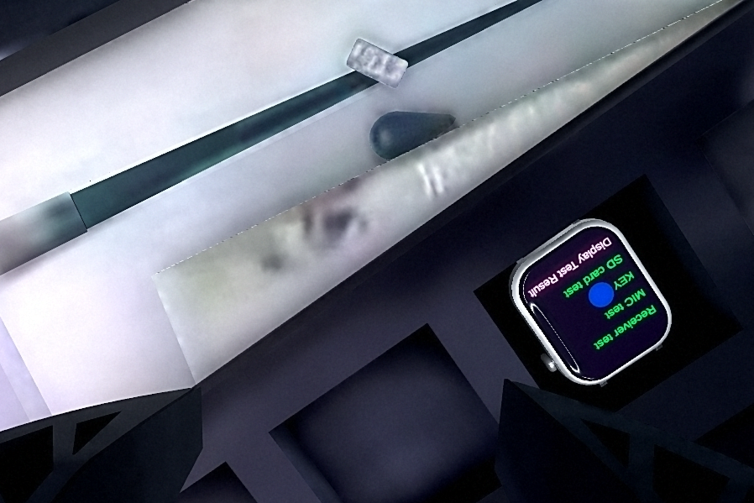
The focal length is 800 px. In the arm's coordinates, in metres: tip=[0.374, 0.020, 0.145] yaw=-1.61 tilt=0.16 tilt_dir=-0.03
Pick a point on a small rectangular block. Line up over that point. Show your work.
Small rectangular block: pixel (379, 70)
Spot straight below the gripper: (342, 306)
Offset right in the picture ≈ 0.010 m
Offset up in the picture ≈ 0.069 m
Picture right, in the arm's axes = (cos(yaw), sin(yaw)) = (cos(-1.61), sin(-1.61)) = (-0.039, -0.999)
Picture up, in the arm's axes = (-sin(yaw), cos(yaw)) = (0.999, -0.039)
Move = offset right × picture right + offset up × picture up = 0.010 × (-0.039, -0.999) + 0.069 × (0.999, -0.039) = (0.069, -0.013) m
Goal = tip + move = (0.374, 0.020) + (0.069, -0.013) = (0.443, 0.007) m
Distance to move = √(0.069² + (-0.013)²) = 0.070 m
Lined up to begin with (within 0.02 m)? 0.070 ≥ 0.02, so no
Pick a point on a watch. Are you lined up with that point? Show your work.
Watch: pixel (599, 299)
Spot straight below the gripper: (342, 306)
Offset right in the picture ≈ 0.075 m
Offset up in the picture ≈ 0.002 m
Picture right, in the arm's axes = (cos(yaw), sin(yaw)) = (cos(-1.61), sin(-1.61)) = (-0.039, -0.999)
Picture up, in the arm's axes = (-sin(yaw), cos(yaw)) = (0.999, -0.039)
Move = offset right × picture right + offset up × picture up = 0.075 × (-0.039, -0.999) + 0.002 × (0.999, -0.039) = (-0.001, -0.075) m
Goal = tip + move = (0.374, 0.020) + (-0.001, -0.075) = (0.373, -0.055) m
Distance to move = √((-0.001)² + (-0.075)²) = 0.075 m
Lined up (within 0.02 m)? 0.075 ≥ 0.02, so no
